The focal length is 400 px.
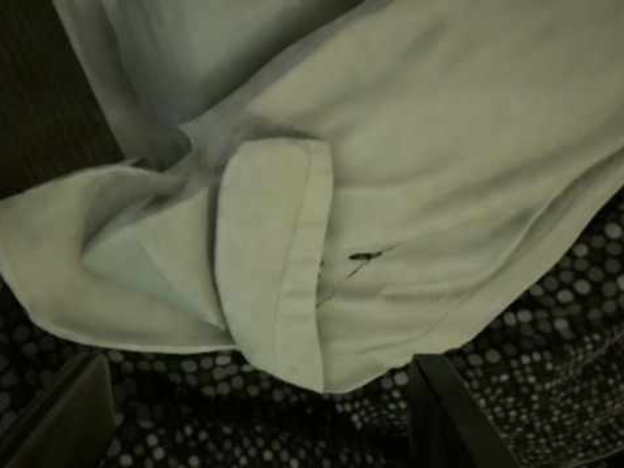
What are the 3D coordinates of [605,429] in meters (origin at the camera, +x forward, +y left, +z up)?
(0.275, -0.188, -0.127)

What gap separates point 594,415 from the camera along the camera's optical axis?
0.859 ft

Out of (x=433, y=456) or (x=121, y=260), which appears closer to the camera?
(x=433, y=456)

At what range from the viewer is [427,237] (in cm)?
22.3

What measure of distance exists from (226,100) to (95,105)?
69.7cm

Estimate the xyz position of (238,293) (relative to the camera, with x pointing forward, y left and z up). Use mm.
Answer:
(192, 36, -29)

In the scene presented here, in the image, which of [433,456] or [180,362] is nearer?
[433,456]

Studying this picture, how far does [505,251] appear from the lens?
0.230 m

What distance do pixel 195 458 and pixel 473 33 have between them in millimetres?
241

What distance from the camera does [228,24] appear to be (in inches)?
8.09

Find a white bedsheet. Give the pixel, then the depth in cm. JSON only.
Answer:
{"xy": [336, 137], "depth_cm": 19.1}

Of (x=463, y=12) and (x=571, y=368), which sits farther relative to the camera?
(x=571, y=368)

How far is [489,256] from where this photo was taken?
9.11 inches

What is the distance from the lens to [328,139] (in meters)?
0.190

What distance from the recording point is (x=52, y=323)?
19.2 centimetres

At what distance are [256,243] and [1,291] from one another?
6.05 inches

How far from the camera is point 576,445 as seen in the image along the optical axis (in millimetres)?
276

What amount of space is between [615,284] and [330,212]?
0.175 metres
